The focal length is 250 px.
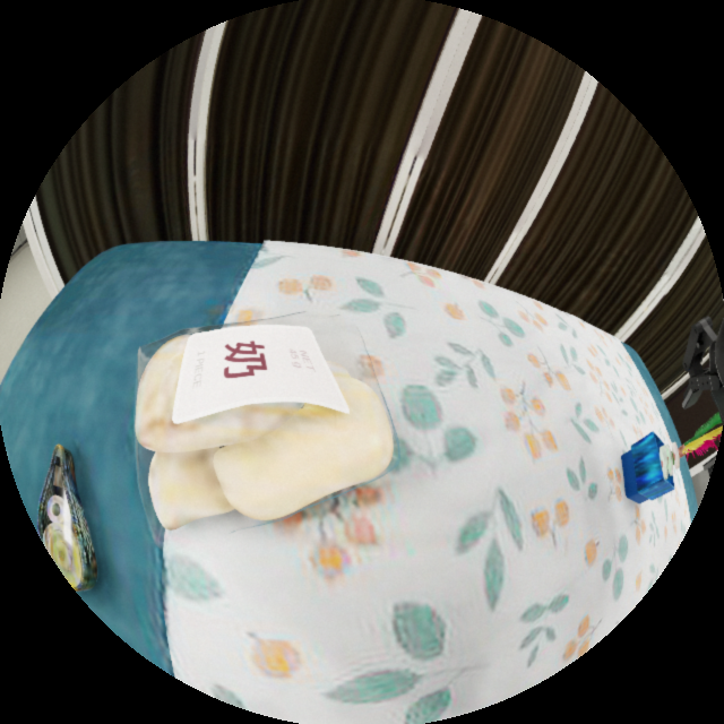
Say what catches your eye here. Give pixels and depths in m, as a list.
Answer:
- blue box [631,456]: 0.155 m

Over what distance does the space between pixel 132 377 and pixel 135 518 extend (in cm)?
8.8

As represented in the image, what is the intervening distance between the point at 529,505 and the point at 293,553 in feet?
0.49

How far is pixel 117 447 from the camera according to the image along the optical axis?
8.8 centimetres

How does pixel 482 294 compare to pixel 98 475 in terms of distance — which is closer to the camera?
pixel 98 475

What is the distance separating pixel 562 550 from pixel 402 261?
32.2 cm

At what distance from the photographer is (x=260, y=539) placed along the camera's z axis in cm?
8.9

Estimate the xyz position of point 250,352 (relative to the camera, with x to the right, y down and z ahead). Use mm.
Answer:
(-45, -4, 95)

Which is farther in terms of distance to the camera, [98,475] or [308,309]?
[308,309]

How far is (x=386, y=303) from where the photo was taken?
0.708 ft

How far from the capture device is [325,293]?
205 mm

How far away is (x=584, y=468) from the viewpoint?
0.15 m

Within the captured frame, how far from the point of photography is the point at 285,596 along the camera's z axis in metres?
0.07

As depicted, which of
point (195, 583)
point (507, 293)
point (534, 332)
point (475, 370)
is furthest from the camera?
point (507, 293)

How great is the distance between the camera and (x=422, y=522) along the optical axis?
0.362 feet

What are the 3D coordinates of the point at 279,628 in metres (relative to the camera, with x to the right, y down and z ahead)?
(-0.036, 0.117, 0.062)

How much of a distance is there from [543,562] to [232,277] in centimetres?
32.6

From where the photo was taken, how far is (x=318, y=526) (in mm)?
99
